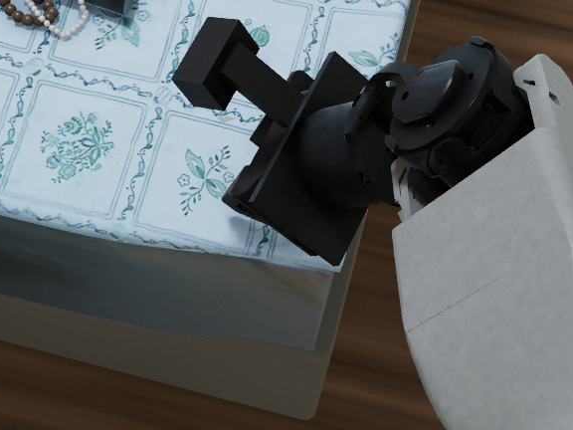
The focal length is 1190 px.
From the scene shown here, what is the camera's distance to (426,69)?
0.56m

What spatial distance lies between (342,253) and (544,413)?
238 millimetres

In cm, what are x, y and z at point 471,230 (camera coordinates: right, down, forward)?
(7.7, 0.6, 49.3)

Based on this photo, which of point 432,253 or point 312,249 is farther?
point 312,249

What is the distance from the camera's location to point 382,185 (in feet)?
1.96

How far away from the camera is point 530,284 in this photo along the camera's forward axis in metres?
0.46

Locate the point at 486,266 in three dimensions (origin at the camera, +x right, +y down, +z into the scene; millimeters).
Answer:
(81, 21, 477)

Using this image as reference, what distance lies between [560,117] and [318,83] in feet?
0.60

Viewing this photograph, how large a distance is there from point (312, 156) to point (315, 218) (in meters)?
0.04

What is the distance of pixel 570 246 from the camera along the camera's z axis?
17.74 inches

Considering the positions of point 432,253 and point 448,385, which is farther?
point 432,253

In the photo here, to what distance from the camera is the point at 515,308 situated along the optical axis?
45.9cm

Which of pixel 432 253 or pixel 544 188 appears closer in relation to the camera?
pixel 544 188

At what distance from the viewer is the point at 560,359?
0.44 metres

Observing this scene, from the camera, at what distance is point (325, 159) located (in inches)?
24.51

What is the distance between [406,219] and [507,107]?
6.9 cm

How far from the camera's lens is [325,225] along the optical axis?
2.153ft
